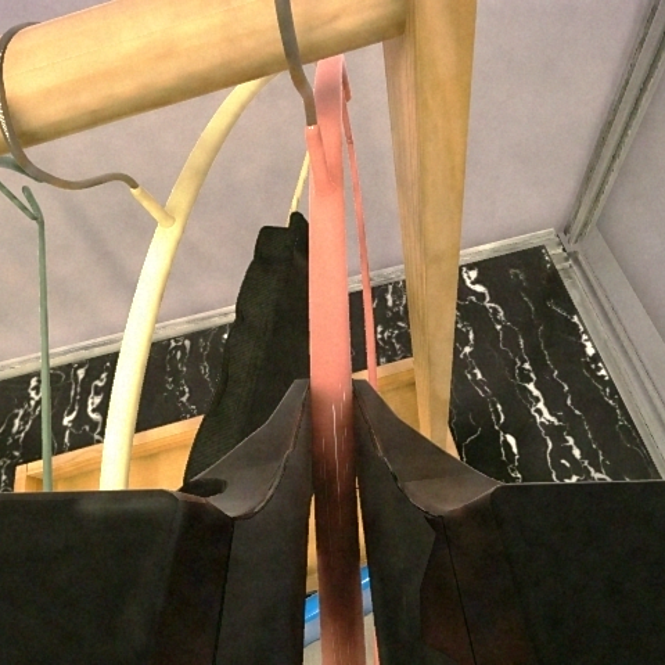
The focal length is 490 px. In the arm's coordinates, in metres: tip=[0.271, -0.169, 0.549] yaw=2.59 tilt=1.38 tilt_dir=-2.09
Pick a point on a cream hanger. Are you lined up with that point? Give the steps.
Cream hanger: at (144, 312)
Going straight down, the gripper lands at: (408, 537)
Error right in the image ≈ -0.080 m
Error up in the image ≈ 0.047 m
Image right, in the arm's axes = (cos(yaw), sin(yaw)) = (cos(2.59), sin(2.59)) = (-0.852, 0.524)
Image up, in the arm's axes = (-sin(yaw), cos(yaw)) = (-0.524, -0.852)
Move = error right · image right + error up · image up = -0.080 · (-0.852, 0.524) + 0.047 · (-0.524, -0.852) = (0.044, -0.082) m
Target = tip + move = (0.271, -0.169) + (0.044, -0.082) = (0.315, -0.251) m
Distance to move = √(0.044² + (-0.082)²) = 0.093 m
Lined up (within 0.02 m)? 0.093 ≥ 0.02, so no
